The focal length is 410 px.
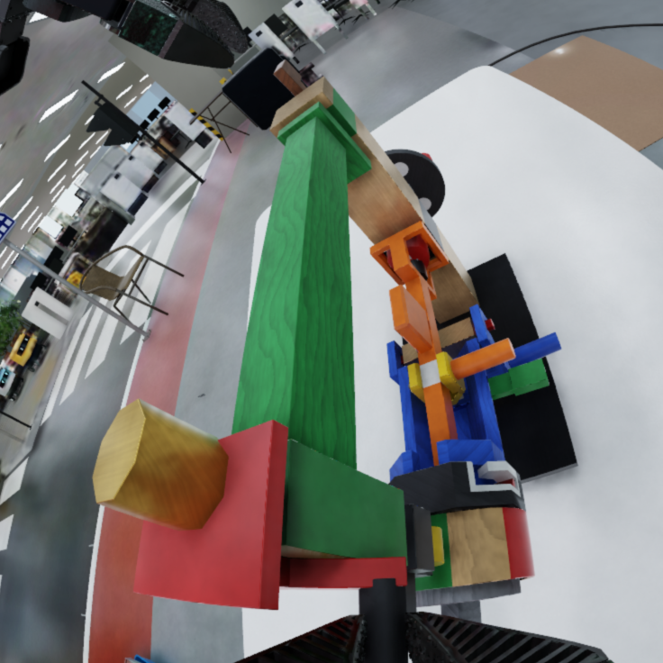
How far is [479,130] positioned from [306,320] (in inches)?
22.50

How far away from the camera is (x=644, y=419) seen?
0.237 m

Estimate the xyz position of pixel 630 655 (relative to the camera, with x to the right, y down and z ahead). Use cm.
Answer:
(19.2, 20.5, 15.5)

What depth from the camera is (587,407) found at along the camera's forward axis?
0.273 meters

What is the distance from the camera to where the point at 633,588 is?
0.593 feet

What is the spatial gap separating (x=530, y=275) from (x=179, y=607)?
1.908 m

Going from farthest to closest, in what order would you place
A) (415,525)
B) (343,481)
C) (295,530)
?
(415,525) > (343,481) > (295,530)

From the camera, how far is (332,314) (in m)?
0.144

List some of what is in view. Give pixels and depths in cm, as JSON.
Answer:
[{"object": "long green beam", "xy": [284, 378], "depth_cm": 11.3}, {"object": "red plate yellow knob", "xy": [230, 506], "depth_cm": 7.5}, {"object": "orange lever", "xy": [422, 337], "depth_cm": 24.4}]

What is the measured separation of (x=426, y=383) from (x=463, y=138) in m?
0.484

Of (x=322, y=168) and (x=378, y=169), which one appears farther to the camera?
(x=378, y=169)

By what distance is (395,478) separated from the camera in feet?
0.617

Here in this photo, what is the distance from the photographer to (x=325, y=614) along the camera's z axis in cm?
31.0

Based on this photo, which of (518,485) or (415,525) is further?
(518,485)

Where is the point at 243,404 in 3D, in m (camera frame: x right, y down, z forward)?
(-0.026, 0.022, 0.119)

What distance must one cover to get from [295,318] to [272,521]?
0.068 meters

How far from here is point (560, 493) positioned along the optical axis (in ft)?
0.830

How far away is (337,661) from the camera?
6.1 cm
